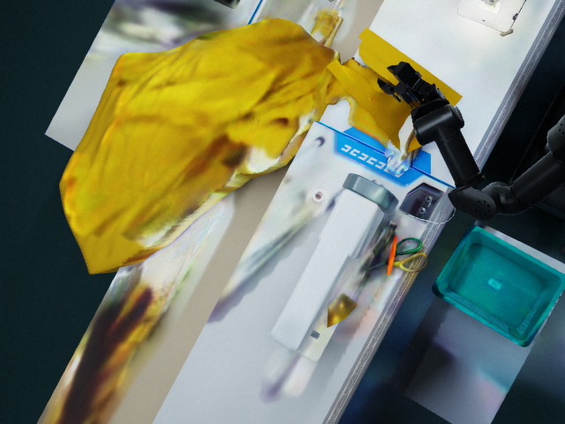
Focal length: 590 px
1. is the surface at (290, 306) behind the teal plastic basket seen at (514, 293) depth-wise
no
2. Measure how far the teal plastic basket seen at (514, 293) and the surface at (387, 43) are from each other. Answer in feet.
3.2 feet
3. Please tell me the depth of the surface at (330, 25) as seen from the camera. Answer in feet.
7.1 feet
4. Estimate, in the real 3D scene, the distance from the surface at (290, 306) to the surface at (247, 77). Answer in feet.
2.6 feet
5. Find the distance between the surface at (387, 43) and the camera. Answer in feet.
6.4 feet
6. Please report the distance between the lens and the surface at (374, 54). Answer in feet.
6.4 feet
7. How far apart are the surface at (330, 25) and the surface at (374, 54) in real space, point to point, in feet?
0.9 feet
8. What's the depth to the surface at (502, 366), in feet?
6.7 feet
